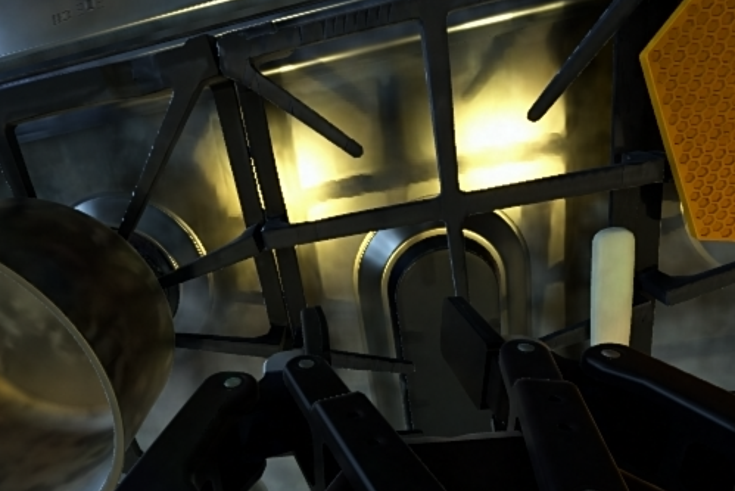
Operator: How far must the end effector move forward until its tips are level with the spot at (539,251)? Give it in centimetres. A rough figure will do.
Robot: Approximately 17 centimetres.
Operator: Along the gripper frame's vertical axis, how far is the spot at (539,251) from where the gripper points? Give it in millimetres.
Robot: 26 millimetres down.
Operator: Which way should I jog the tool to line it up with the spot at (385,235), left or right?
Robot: Right.
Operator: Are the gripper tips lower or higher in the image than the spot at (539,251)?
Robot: Lower.
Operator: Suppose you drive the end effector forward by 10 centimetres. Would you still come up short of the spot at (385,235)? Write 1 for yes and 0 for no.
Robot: 1
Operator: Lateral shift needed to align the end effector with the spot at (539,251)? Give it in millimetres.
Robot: 150 millimetres to the right.
